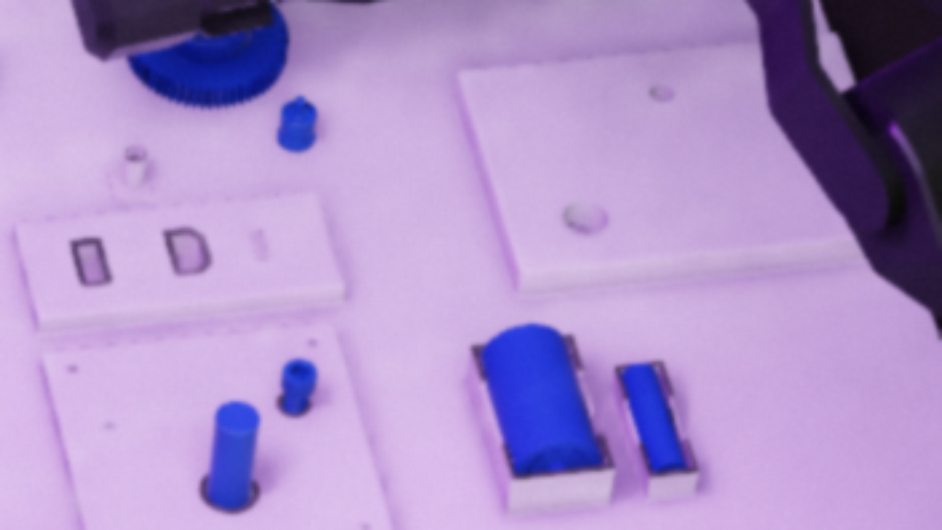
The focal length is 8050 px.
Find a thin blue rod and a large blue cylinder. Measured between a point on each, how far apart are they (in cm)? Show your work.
Thin blue rod: at (659, 456), depth ≈ 292.4 cm
Large blue cylinder: at (552, 440), depth ≈ 290.3 cm
Difference in the image plane ≈ 4.1 cm
Depth difference = 292.4 - 290.3 = 2.1 cm
Straight-line distance = √(difference in the image plane² + depth difference²) = √(4.1² + 2.1²) = 4.6 cm
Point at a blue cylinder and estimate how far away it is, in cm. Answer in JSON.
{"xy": [226, 485], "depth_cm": 289.7}
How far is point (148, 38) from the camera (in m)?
2.94
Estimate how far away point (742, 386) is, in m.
2.97
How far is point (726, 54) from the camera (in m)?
3.07
